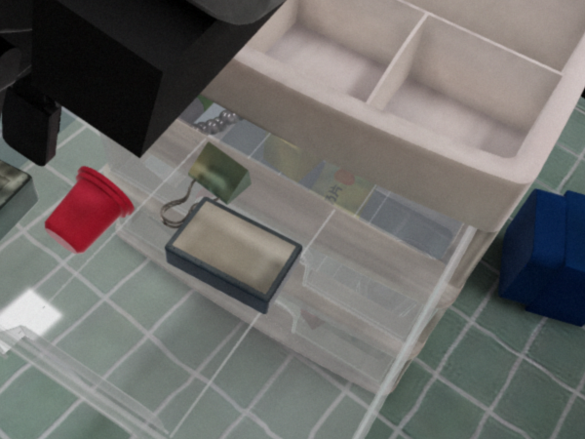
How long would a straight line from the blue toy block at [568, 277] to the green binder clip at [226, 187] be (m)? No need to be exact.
approximately 0.23 m
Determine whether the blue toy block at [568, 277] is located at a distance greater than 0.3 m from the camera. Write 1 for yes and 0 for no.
1
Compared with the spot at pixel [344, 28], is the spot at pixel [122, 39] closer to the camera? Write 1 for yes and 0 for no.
1
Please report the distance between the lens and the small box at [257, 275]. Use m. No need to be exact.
approximately 0.27 m
